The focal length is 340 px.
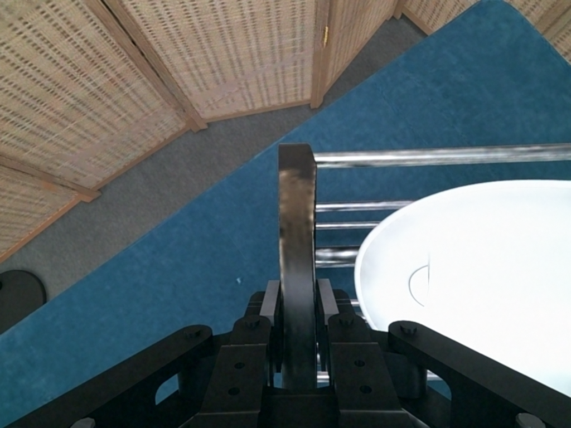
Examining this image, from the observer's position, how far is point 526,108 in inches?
23.28

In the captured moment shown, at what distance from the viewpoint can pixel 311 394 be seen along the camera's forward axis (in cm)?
8.1

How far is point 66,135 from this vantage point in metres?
0.996

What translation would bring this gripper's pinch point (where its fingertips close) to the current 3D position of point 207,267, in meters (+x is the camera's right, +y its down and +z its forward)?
(-0.137, 0.048, 0.425)

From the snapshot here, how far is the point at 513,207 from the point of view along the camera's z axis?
0.515 ft

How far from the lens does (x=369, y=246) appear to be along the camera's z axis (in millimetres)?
183

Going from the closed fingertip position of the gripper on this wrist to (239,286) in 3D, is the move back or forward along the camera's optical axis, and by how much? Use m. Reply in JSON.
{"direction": "forward", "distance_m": 0.418}

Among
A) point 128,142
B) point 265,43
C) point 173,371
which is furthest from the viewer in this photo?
point 128,142

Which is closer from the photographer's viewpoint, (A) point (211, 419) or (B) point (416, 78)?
(A) point (211, 419)

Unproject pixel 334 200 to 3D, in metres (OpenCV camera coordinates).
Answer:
(0.083, -0.023, 0.583)

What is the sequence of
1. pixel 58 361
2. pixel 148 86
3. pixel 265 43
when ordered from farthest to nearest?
pixel 148 86
pixel 265 43
pixel 58 361

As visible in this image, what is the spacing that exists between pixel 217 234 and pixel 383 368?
52.3cm

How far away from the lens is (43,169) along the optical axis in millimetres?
1061

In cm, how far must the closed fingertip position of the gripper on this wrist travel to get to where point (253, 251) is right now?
43.0

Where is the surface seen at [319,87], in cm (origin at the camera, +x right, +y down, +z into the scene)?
(12.3, -45.4, 123.4)

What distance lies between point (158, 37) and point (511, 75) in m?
0.783

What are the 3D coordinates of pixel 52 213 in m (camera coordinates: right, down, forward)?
(-0.868, -0.001, 1.283)

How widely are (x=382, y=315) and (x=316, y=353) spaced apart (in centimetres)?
7.3

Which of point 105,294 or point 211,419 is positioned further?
point 105,294

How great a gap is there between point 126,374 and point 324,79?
125.4cm

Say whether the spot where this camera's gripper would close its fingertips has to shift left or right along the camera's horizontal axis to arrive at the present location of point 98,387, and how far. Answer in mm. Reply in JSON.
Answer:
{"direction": "left", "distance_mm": 52}

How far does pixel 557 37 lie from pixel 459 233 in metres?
1.207

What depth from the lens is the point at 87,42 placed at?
78.5 centimetres

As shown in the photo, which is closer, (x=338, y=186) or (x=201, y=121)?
(x=338, y=186)

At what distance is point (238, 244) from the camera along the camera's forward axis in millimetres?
579

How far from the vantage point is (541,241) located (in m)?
0.155
